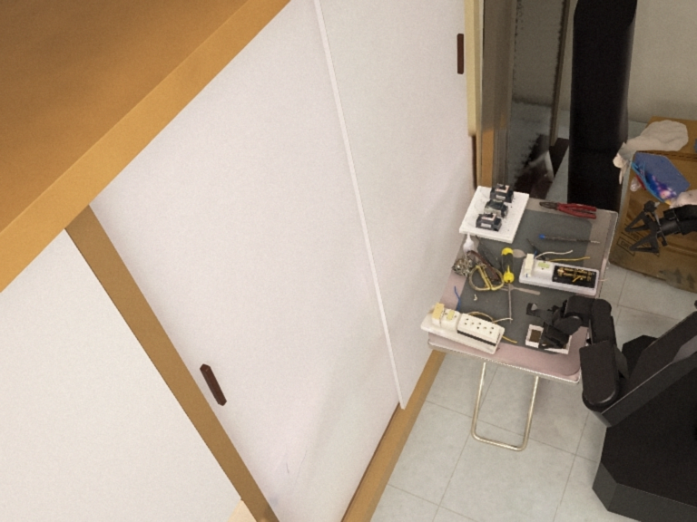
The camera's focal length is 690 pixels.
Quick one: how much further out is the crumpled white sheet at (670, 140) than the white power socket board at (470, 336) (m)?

0.75 metres

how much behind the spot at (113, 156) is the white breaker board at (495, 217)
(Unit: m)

1.41 metres

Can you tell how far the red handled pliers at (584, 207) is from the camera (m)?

2.34 metres

